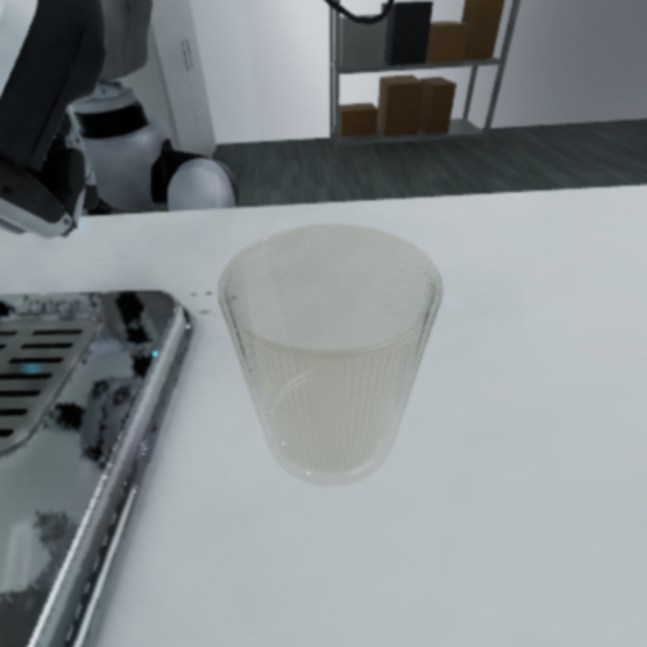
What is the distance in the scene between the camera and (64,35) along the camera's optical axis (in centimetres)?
16.2

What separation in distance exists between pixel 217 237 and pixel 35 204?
216mm

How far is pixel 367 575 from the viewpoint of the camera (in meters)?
0.17

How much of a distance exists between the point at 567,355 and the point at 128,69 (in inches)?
22.17

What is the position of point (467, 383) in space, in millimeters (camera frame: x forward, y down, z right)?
(244, 35, 86)

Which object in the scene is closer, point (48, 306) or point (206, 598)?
point (206, 598)

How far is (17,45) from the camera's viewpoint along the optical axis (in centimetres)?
14.7

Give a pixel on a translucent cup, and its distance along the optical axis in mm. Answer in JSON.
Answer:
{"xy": [335, 334], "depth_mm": 225}

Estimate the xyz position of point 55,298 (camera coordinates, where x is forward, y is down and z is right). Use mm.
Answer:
(274, -20, -200)

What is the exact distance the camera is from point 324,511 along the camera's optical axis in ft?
0.62

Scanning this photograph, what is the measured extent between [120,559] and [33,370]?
0.12 m

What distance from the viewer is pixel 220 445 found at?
0.21 m

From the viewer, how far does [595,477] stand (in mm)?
201

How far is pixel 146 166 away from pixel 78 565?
0.51 meters

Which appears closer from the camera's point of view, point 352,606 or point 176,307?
point 352,606

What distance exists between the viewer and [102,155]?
1.640 ft

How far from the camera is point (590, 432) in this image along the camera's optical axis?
219 millimetres
